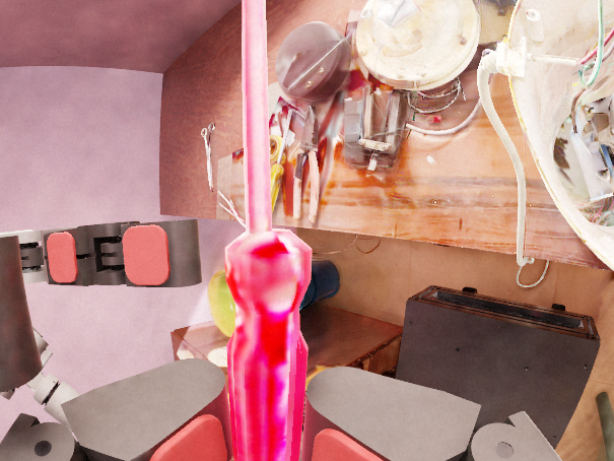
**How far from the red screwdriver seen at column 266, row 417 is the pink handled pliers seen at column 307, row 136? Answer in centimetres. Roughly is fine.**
48 centimeters

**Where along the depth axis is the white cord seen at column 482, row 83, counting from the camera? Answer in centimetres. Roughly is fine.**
16 centimeters

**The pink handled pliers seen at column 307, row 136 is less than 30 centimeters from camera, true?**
no

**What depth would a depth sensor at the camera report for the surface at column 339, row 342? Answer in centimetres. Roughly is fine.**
105 centimeters

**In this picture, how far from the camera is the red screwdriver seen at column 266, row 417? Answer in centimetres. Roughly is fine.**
8 centimeters

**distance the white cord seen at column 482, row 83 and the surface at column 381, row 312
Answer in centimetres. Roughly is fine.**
122 centimeters

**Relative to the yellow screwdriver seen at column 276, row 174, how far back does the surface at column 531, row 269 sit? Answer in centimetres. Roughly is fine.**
28 centimeters

